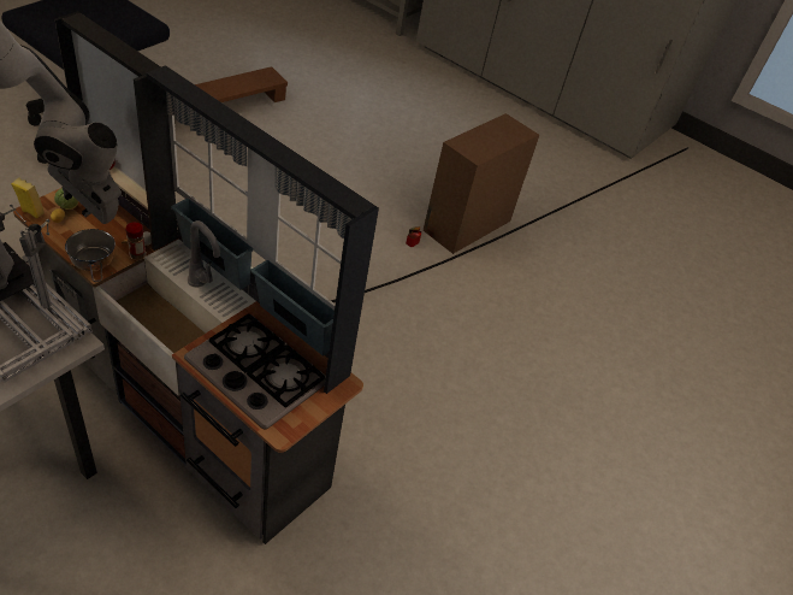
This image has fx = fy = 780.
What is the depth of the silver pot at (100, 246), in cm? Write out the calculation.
Physical size ≈ 13.0 cm
Edges: (67, 240), (110, 261)
Size in the image = √((110 - 67)² + (261 - 240)²) = 48 px
Depth = focal length · physical size / size in the image = 780 · 13.0 / 48 = 211.2 cm
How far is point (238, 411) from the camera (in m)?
1.81
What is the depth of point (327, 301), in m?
1.80
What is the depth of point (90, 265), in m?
2.00
